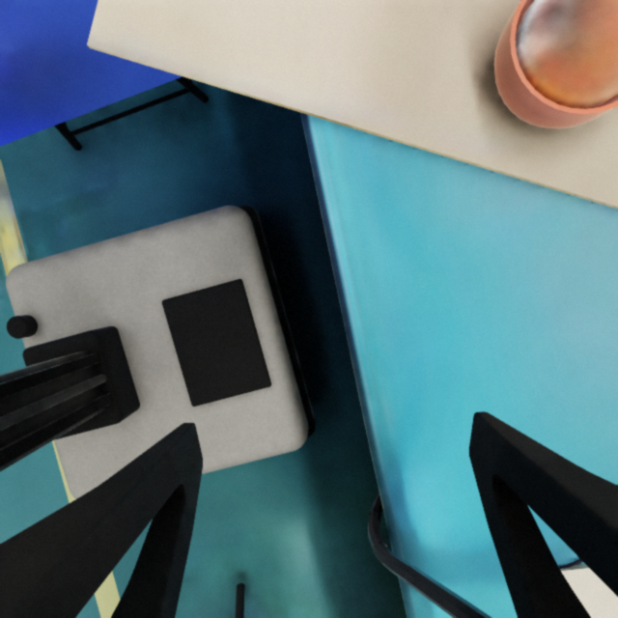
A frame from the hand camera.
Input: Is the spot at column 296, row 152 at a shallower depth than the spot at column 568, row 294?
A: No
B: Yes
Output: A: No
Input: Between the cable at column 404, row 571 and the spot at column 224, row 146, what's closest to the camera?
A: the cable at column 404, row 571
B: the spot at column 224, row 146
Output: A: the cable at column 404, row 571
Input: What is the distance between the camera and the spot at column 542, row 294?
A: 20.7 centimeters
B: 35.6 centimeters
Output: A: 20.7 centimeters
